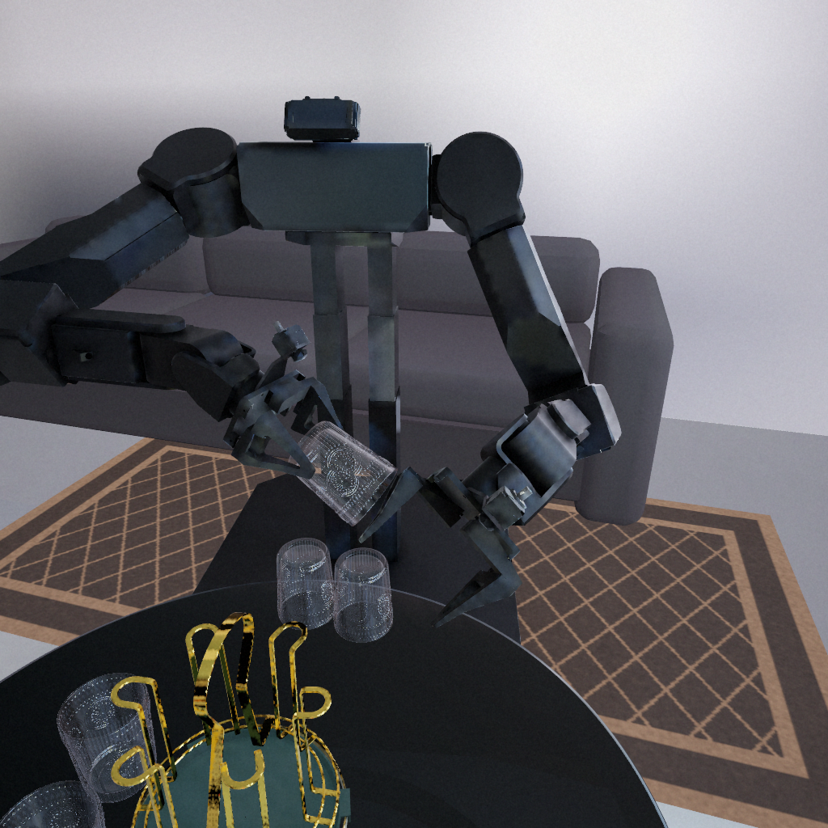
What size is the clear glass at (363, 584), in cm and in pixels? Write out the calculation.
Physical size ≈ 11.8 cm
Edge pixels: (363, 547), (363, 642)
Size in pixels = 642 − 547 = 95 px
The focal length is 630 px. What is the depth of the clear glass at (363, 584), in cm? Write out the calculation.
Depth = focal length × physical size / size in pixels = 630 × 11.8 / 95 = 78.3 cm
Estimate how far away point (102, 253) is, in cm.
80.5
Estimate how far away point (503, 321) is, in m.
0.88
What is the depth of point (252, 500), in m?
1.47
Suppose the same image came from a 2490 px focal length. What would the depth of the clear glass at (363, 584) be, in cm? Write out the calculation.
Depth = focal length × physical size / size in pixels = 2490 × 11.8 / 95 = 309.3 cm
